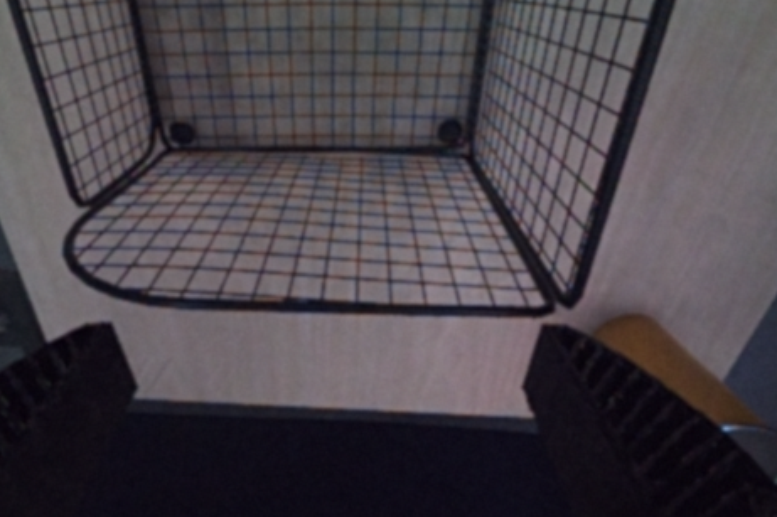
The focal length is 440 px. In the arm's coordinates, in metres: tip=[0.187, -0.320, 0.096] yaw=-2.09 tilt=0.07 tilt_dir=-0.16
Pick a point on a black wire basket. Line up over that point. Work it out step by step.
Black wire basket: pixel (654, 41)
Spot straight below the gripper: (350, 125)
Offset right in the image ~ 0.081 m
Offset up in the image ~ 0.073 m
Image right, in the arm's axes = (cos(yaw), sin(yaw)) = (cos(-2.09), sin(-2.09)) = (-0.496, -0.868)
Image up, in the arm's axes = (-sin(yaw), cos(yaw)) = (0.868, -0.496)
Move = offset right * image right + offset up * image up = 0.081 * (-0.496, -0.868) + 0.073 * (0.868, -0.496) = (0.023, -0.107) m
Goal = tip + move = (0.187, -0.320) + (0.023, -0.107) = (0.210, -0.427) m
Length of the move = sqrt(0.023**2 + (-0.107)**2) = 0.109 m
Lined up before the move (within 0.02 m)? 0.109 >= 0.02, so no
